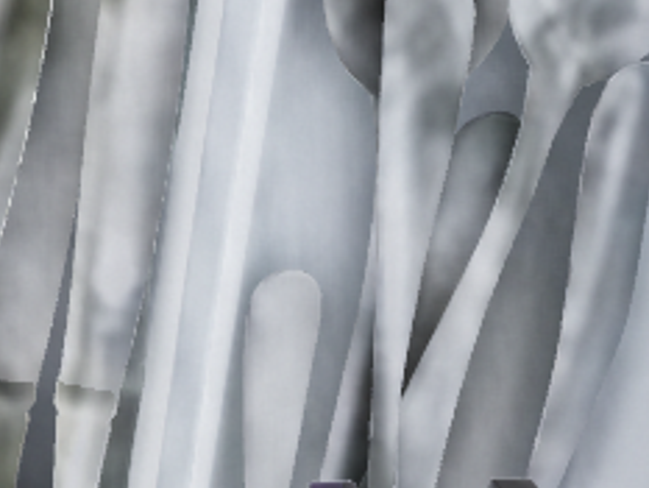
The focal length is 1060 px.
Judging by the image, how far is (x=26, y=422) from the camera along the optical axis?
20.7cm

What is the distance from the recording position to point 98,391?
0.674ft

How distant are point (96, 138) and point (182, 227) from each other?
30 millimetres

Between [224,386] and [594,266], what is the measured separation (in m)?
0.077

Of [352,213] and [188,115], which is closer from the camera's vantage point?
[188,115]

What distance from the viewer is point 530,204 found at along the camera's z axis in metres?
0.217

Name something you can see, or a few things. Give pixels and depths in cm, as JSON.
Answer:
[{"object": "knife", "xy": [98, 296], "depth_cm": 20.3}]

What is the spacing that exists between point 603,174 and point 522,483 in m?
0.071

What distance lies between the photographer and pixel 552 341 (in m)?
0.222

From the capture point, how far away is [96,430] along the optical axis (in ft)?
0.674

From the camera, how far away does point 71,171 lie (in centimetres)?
20.1

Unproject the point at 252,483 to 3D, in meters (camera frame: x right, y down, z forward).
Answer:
(-0.015, 0.049, 0.212)

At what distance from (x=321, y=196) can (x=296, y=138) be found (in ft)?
0.041

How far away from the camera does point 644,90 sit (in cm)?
20.8

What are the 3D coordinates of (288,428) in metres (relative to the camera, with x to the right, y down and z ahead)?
(-0.007, 0.038, 0.214)

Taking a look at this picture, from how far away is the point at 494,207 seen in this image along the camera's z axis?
0.207 metres
